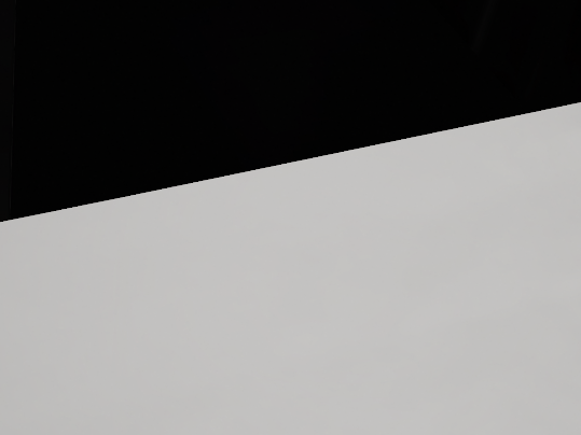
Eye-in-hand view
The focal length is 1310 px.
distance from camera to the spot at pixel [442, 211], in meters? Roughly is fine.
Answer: Approx. 0.44 m
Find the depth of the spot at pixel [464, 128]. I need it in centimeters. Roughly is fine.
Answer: Approx. 48 cm
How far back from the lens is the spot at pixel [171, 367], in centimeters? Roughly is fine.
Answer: Approx. 37 cm
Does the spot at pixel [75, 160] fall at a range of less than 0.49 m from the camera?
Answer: Nope
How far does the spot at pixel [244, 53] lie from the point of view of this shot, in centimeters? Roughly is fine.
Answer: Approx. 123 cm
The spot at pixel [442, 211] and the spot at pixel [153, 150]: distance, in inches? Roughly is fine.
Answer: Approx. 27 in
